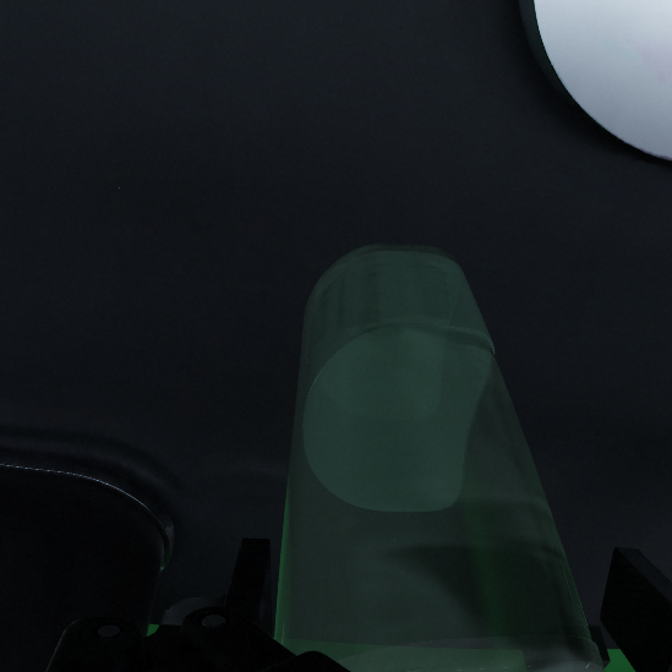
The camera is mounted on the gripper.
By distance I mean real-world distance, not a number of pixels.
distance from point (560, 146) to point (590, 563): 0.30 metres
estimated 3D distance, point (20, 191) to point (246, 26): 0.13 metres
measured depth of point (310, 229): 0.29 metres
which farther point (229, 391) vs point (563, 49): Point (229, 391)
